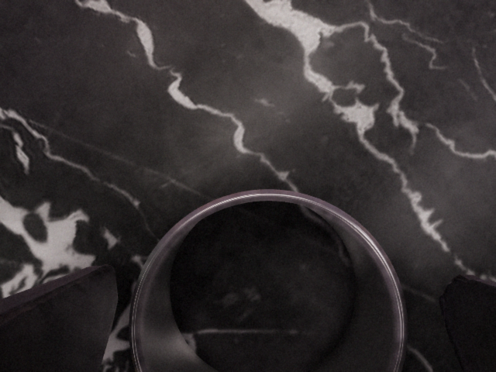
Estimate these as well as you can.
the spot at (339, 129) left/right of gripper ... right
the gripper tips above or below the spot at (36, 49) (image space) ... below
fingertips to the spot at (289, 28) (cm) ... 7.1
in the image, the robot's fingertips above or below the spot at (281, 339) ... above
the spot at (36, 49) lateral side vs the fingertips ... left
